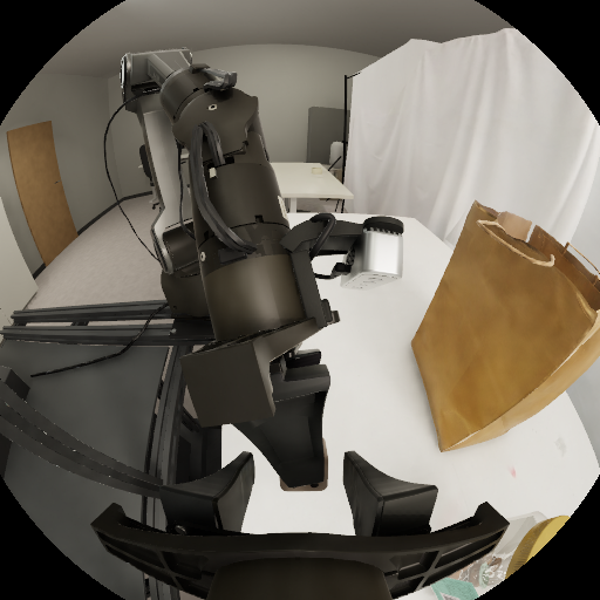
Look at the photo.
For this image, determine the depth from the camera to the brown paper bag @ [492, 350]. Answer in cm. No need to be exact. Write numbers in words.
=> Nineteen centimetres.
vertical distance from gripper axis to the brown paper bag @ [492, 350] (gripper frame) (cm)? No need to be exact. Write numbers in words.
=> Up six centimetres.
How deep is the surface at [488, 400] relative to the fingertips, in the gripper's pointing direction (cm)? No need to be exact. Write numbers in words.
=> Six centimetres.
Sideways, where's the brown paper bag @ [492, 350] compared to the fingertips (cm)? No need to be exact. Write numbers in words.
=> Right twenty centimetres.
